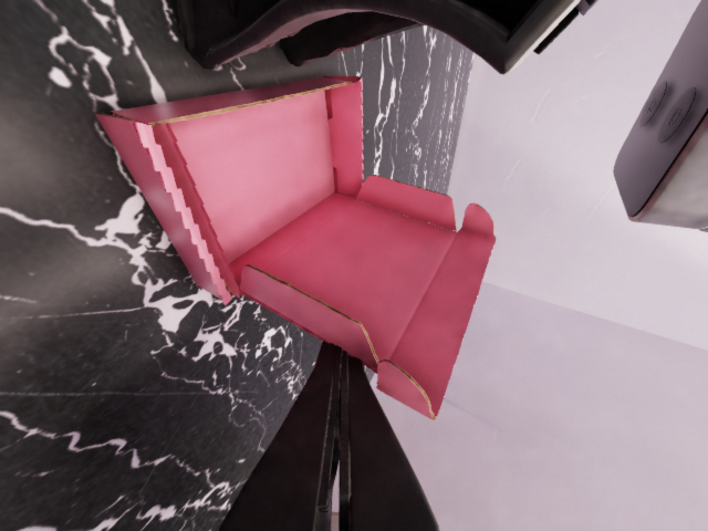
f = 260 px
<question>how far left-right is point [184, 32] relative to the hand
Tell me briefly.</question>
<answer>5.6 centimeters left.</answer>
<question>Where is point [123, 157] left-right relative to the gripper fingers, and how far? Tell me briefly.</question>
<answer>Close to 7.7 centimeters left.</answer>
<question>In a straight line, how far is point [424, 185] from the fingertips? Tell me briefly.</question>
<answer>approx 38.8 centimeters</answer>
